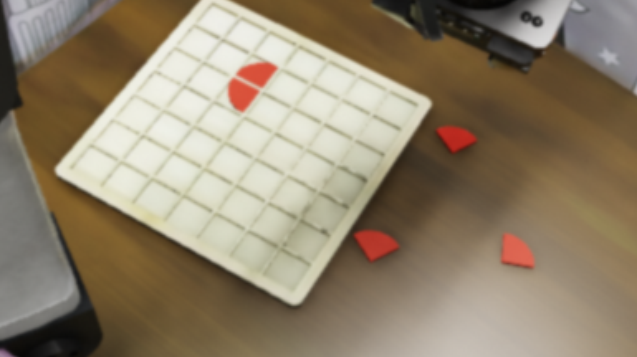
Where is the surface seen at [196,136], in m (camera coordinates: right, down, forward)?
(-0.098, -0.034, 0.827)

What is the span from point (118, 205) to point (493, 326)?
0.296 meters

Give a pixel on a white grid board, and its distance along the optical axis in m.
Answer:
[179, 171], 0.809 m

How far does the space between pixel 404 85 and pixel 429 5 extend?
390mm

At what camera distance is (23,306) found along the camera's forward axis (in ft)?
1.746

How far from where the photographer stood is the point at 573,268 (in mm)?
792

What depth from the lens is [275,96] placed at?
0.849 meters

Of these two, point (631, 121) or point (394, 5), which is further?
point (631, 121)

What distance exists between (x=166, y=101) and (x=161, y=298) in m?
0.173

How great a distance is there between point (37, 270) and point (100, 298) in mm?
240

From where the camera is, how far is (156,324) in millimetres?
746

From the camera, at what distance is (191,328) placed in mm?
746

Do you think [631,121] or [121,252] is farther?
[631,121]

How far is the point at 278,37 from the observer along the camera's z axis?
88.4cm

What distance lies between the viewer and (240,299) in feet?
2.494

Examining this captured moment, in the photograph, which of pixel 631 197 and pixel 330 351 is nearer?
pixel 330 351

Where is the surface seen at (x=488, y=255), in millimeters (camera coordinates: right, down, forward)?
(131, 59, 793)

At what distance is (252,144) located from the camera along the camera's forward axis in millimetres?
826
